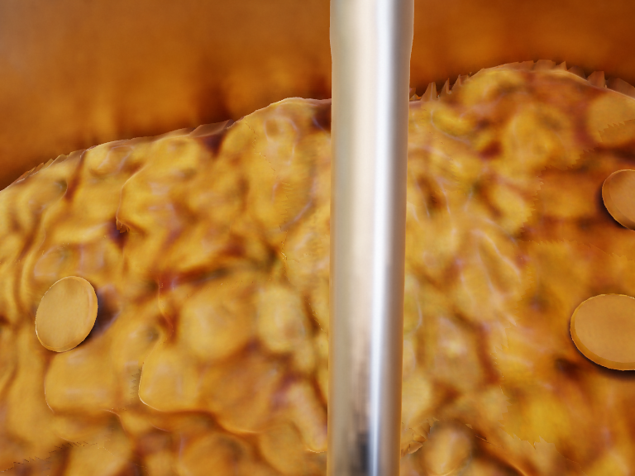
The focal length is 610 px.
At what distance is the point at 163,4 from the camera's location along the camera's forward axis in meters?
0.217

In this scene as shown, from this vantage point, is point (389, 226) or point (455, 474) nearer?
point (389, 226)

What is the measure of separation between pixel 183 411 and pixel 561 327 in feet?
0.426

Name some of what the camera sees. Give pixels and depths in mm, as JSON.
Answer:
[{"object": "large metal ladle", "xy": [381, 92], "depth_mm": 132}]

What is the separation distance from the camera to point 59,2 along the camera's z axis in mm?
211

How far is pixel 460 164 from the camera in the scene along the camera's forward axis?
0.234m

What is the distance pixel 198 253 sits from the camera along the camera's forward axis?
0.733 feet

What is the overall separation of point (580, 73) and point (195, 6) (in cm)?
16.4

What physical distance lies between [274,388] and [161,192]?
0.296 feet

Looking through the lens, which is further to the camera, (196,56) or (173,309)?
(196,56)

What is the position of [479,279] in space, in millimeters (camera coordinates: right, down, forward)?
(58, 15, 215)

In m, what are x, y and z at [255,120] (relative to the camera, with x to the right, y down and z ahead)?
(-0.026, -0.048, 0.248)

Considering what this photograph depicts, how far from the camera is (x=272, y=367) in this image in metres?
0.218

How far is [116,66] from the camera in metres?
0.239

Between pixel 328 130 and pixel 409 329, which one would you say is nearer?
pixel 409 329

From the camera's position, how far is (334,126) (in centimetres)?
13.7

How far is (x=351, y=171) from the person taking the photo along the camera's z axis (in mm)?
132

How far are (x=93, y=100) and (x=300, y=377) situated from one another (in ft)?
0.472
